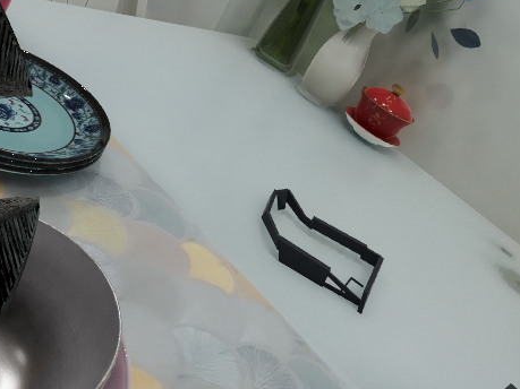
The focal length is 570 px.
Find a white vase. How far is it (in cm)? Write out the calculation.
Location: (342, 59)
Edge pixels: (317, 99), (360, 28)
Size in pixels = √((360 − 317)² + (99 − 28)²) = 83 px
Actual size ≈ 14.3 cm
Depth = focal length × actual size / size in pixels = 570 × 14.3 / 83 = 98.2 cm
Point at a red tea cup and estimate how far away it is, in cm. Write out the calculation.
Location: (388, 122)
Edge pixels: (358, 102), (400, 131)
Size in pixels = √((400 − 358)² + (131 − 102)²) = 51 px
Actual size ≈ 8.9 cm
Depth = focal length × actual size / size in pixels = 570 × 8.9 / 51 = 99.5 cm
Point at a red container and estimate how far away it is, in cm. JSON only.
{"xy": [394, 102], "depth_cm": 97.4}
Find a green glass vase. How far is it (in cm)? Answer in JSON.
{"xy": [282, 39], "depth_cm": 104.4}
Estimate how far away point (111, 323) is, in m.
0.26
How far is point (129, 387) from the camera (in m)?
0.25
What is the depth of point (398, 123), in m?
0.98
